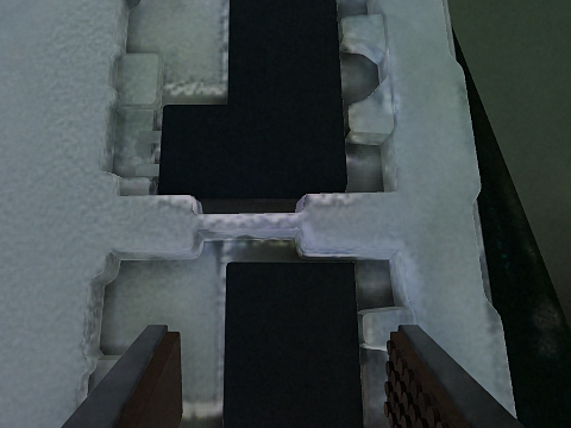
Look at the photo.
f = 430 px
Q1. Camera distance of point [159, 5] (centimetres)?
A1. about 15.6cm

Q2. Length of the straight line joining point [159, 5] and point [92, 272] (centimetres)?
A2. about 9.9cm

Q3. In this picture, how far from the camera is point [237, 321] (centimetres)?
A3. about 12.3cm

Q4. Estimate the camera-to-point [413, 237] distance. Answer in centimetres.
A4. about 12.9cm

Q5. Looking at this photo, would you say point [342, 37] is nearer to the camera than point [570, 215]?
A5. yes

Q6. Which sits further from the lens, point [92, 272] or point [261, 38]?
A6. point [261, 38]

